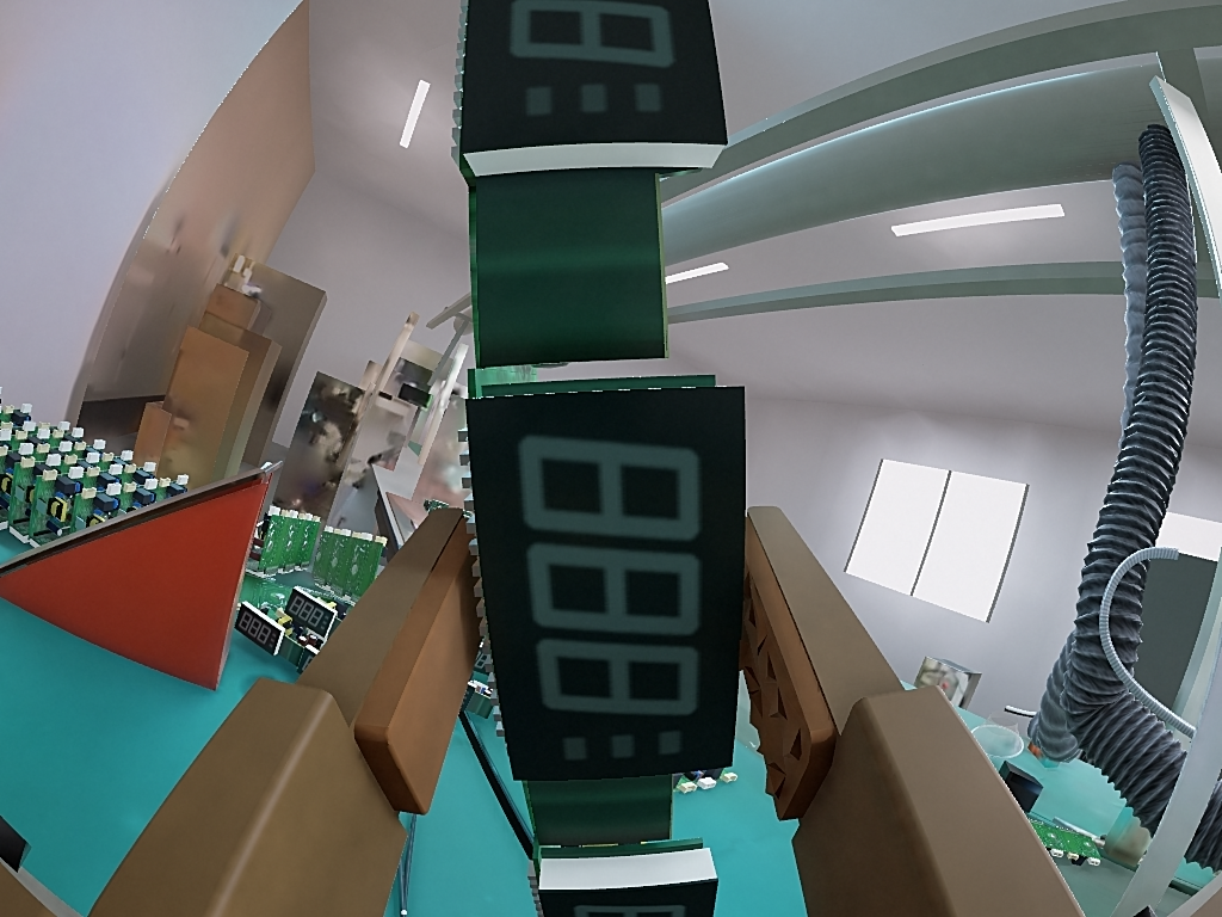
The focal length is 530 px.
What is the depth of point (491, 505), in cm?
5.0
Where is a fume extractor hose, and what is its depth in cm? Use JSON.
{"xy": [1128, 732], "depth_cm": 27.2}
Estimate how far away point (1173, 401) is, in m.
0.339
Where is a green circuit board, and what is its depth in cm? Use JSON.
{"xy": [563, 482], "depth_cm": 5.0}
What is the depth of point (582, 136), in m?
0.045
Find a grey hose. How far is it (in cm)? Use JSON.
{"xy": [1134, 548], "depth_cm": 33.2}
